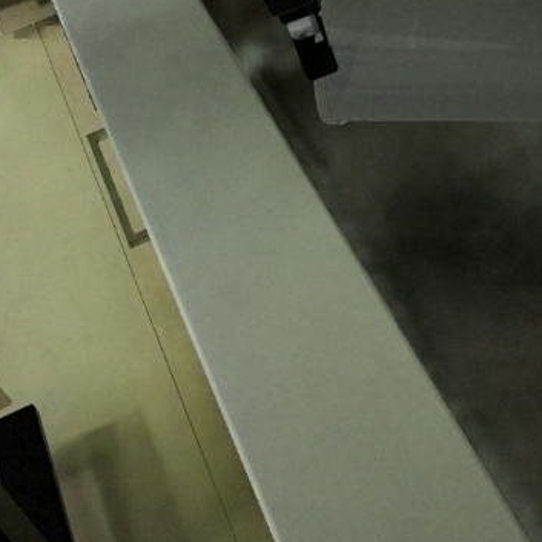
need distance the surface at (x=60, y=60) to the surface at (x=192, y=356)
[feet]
2.9

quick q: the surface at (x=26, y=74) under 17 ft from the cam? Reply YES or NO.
YES

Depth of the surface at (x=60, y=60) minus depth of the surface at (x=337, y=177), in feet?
4.6

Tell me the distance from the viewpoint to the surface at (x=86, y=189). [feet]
6.4

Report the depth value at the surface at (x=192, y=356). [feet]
5.4

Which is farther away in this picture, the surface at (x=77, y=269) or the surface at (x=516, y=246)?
surface at (x=77, y=269)

